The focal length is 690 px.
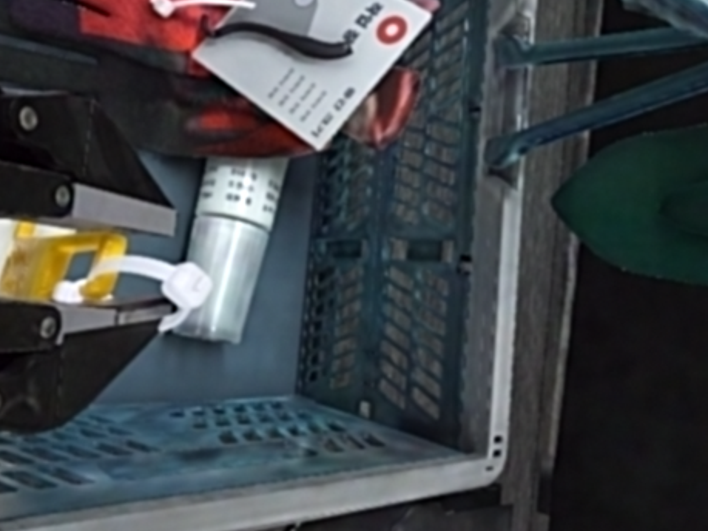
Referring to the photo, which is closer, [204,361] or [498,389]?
[498,389]

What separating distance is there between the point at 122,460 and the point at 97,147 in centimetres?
13.6

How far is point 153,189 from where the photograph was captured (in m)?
0.159

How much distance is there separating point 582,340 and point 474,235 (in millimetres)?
241

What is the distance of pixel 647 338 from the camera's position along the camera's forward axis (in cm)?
43.6

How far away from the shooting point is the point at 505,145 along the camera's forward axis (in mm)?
264

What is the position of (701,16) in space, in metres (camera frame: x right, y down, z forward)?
(0.083, -0.060, 0.155)

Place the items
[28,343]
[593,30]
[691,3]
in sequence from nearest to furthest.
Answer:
1. [28,343]
2. [691,3]
3. [593,30]

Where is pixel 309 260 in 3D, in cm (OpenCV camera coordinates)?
(-2.3, -0.3, 38.2)

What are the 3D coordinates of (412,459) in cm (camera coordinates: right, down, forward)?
(2.2, 7.1, 25.6)

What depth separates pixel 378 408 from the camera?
0.323m

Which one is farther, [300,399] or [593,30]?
[593,30]

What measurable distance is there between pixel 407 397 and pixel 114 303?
17.7 centimetres

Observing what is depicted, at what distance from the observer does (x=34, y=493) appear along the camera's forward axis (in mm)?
203

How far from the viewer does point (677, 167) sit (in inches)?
10.32

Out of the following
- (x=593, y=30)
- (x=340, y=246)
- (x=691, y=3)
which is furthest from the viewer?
(x=593, y=30)

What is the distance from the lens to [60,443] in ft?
0.844

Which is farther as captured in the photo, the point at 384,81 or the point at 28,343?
the point at 384,81

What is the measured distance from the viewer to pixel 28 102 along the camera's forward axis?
12.0cm

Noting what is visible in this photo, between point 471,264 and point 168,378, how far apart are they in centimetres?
15.7

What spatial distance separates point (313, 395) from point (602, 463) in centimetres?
21.5

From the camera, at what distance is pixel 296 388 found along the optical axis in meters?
0.380

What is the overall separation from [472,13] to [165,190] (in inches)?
6.39
